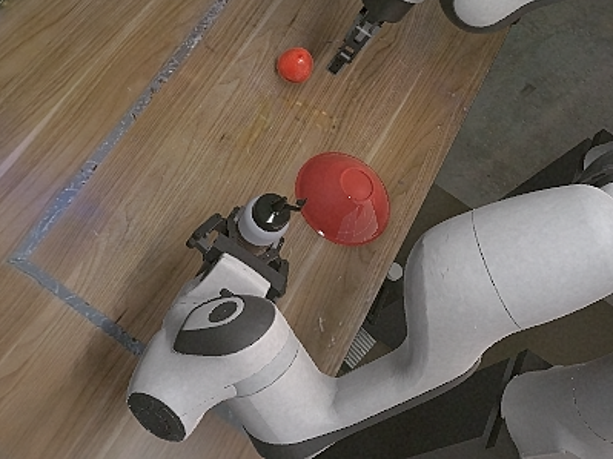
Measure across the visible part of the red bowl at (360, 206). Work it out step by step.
Physical span ~ 16.4 cm
Edge pixels: (305, 162), (379, 235)
Span in pixels = sqrt((379 - 305)**2 + (235 - 162)**2) = 104 px
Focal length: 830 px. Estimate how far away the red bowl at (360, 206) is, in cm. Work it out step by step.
Depth = focal length * physical span / span in pixels = 830 * 16.4 / 104 = 130.9 cm
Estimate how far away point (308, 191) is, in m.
1.296
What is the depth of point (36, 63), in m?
1.287
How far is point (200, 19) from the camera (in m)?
1.419
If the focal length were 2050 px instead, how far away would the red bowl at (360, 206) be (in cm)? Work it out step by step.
Depth = focal length * physical span / span in pixels = 2050 * 16.4 / 104 = 323.3 cm
